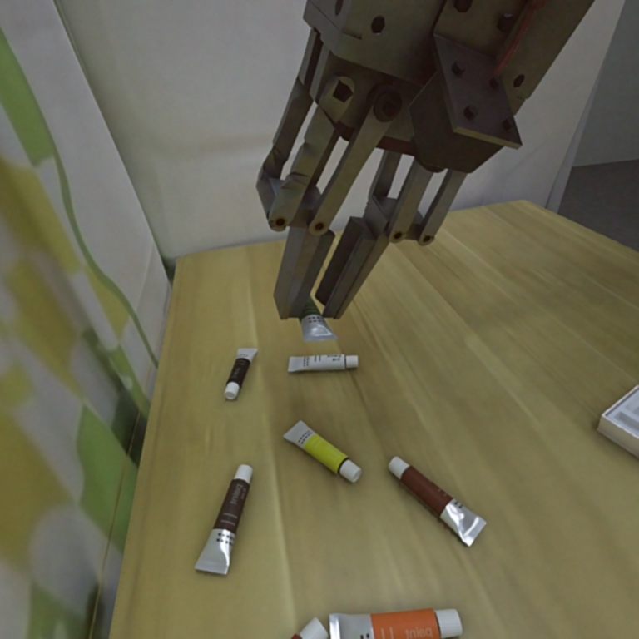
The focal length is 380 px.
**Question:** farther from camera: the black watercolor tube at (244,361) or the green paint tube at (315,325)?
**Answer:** The black watercolor tube.

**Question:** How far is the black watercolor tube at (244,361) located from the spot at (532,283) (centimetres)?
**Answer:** 34.7 cm.

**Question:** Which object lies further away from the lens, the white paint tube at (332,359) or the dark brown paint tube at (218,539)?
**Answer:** The white paint tube.

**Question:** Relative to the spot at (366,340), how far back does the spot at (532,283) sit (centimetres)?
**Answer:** 6.6 cm.

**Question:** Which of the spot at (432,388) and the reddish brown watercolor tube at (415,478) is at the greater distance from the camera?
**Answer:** The spot at (432,388).

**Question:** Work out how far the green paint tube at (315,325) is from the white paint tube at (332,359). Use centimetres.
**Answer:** 13.3 cm.

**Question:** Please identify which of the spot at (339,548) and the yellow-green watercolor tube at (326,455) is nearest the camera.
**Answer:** The spot at (339,548).

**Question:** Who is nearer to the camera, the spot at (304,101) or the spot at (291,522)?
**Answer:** The spot at (304,101).

